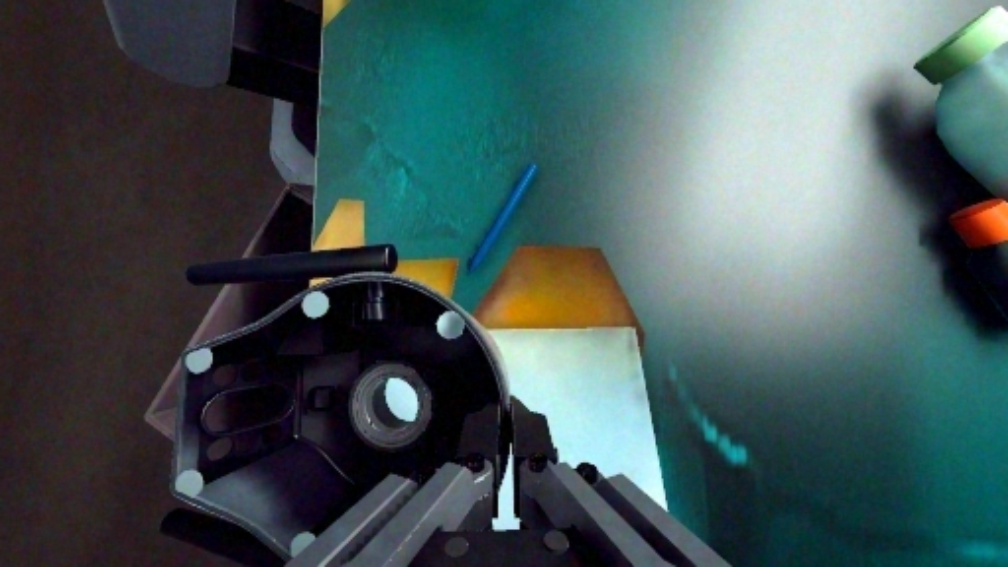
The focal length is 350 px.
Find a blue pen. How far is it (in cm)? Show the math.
Location: (489, 245)
Opposite edges: (469, 273), (534, 165)
Size in the image = sqrt((534 - 469)**2 + (273 - 165)**2) = 126 px
Physical size ~ 10.6 cm
Distance from the camera = focal length * physical size / size in the image = 350 * 10.6 / 126 = 29.4 cm
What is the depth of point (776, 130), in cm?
28.7
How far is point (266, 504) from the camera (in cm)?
15.6
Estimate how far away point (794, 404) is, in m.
0.267
